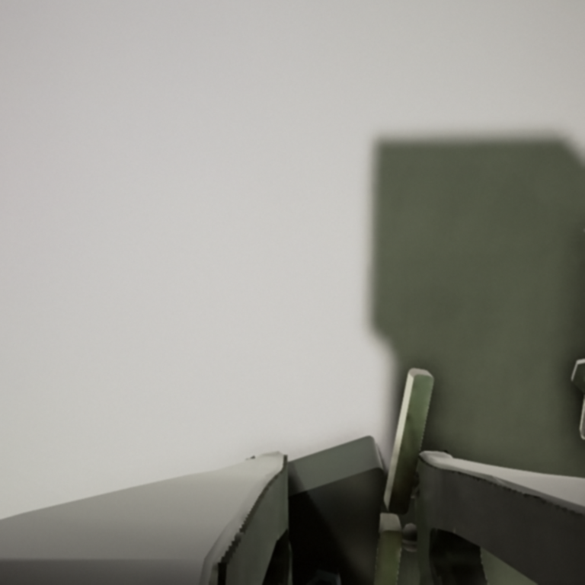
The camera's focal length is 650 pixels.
In this picture, how far from the camera is pixel <496, 506>? Measure in cm. Return JSON. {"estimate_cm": 6.5}
Checking: how far is pixel <354, 509> from pixel <455, 308>? Measure in cm. Return JSON. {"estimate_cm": 3.4}
Next, the distance between pixel <292, 388> and pixel <391, 223>. Measure in cm. Return JSON. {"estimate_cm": 3.0}
